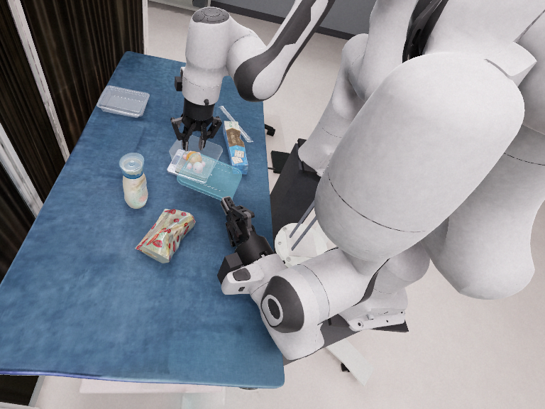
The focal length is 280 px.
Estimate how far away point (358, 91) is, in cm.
73.7
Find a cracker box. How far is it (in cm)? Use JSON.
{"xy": [235, 140], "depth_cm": 92.9}
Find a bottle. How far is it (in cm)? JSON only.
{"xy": [138, 185], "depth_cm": 68.3}
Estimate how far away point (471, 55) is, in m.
0.188
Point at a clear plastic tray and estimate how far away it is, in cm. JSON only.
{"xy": [120, 100], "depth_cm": 95.1}
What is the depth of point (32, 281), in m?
0.591
